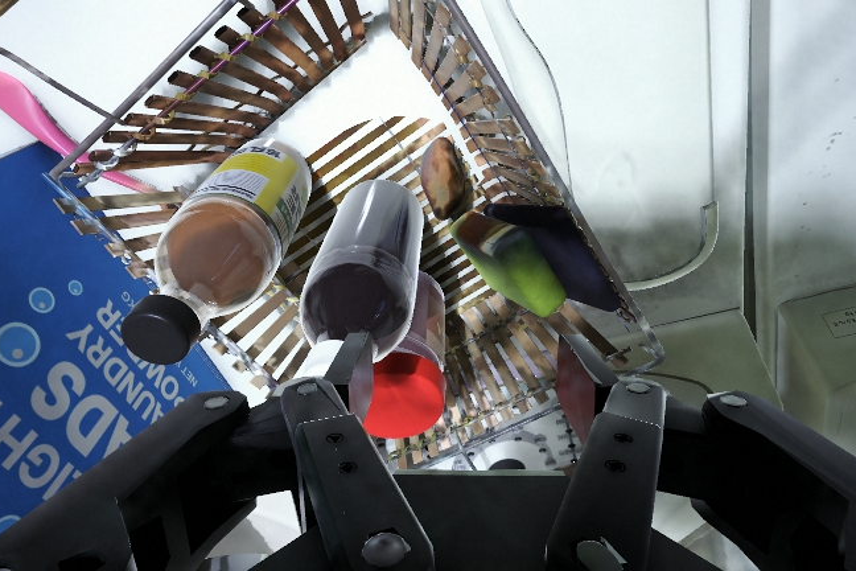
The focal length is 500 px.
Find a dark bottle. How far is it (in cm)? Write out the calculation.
Location: (367, 280)
Endpoints: (307, 274), (417, 285)
Size in the image = √((417 - 307)² + (285 - 274)²) = 111 px
Actual size ≈ 6.4 cm
Distance = focal length × actual size / size in the image = 500 × 6.4 / 111 = 28.8 cm
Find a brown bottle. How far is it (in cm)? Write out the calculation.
Location: (241, 239)
Endpoints: (195, 191), (277, 271)
Size in the image = √((277 - 195)² + (271 - 191)²) = 115 px
Actual size ≈ 6.2 cm
Distance = focal length × actual size / size in the image = 500 × 6.2 / 115 = 27.0 cm
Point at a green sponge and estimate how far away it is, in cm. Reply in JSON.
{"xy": [515, 278], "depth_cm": 33.2}
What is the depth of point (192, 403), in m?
0.106
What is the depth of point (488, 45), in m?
0.332
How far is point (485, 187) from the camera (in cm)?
38.5
